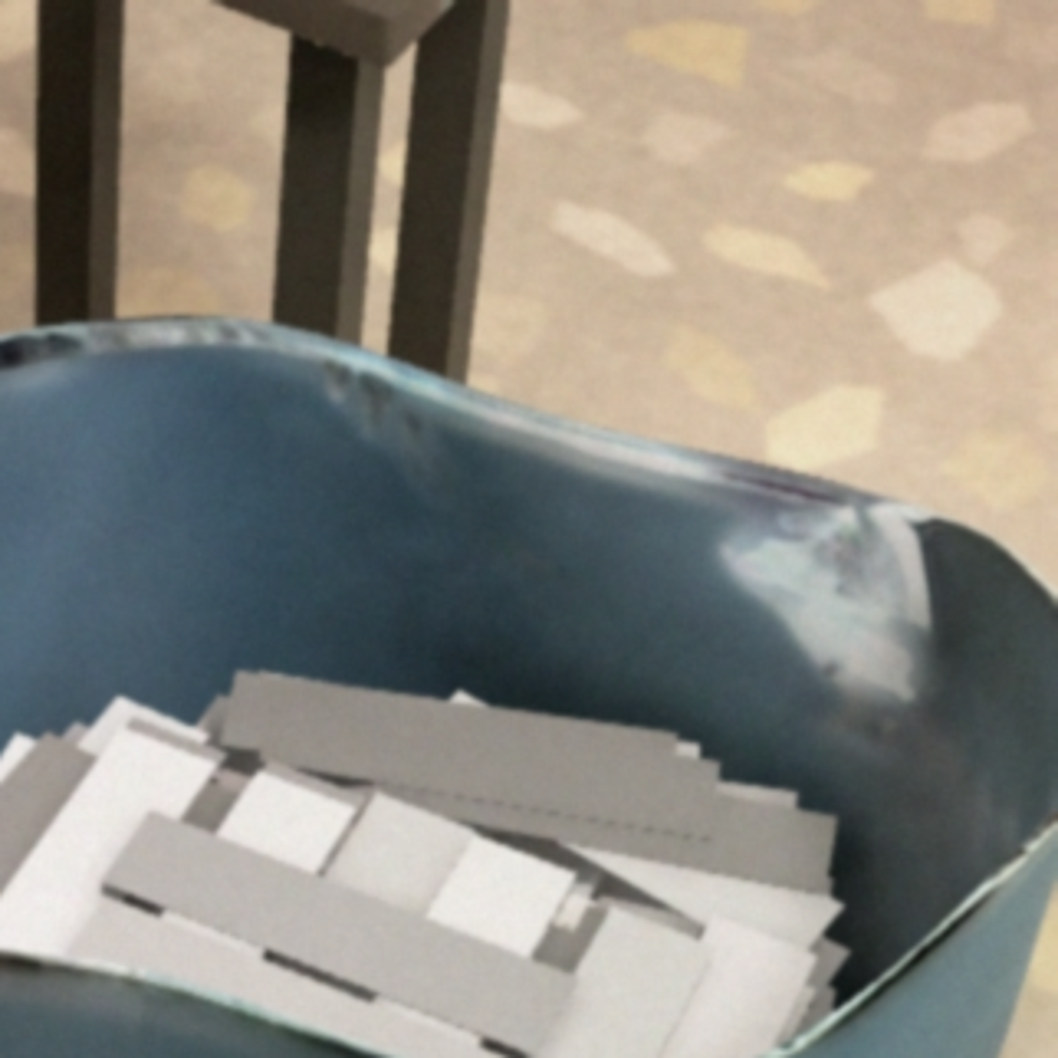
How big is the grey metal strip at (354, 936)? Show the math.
Real size ≈ 15.2 cm
Endpoints: (125, 844), (558, 1018)
Size in the image = √((558 - 125)² + (1018 - 844)²) = 467 px
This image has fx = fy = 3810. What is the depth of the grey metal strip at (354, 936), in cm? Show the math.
Distance from the camera = focal length · real size / size in the image = 3810 · 15.2 / 467 = 124.0 cm
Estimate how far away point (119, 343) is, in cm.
123.5
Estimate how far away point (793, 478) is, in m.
1.207
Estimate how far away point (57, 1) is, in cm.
233.8
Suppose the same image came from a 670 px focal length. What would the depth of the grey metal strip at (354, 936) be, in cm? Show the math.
Distance from the camera = focal length · real size / size in the image = 670 · 15.2 / 467 = 21.8 cm
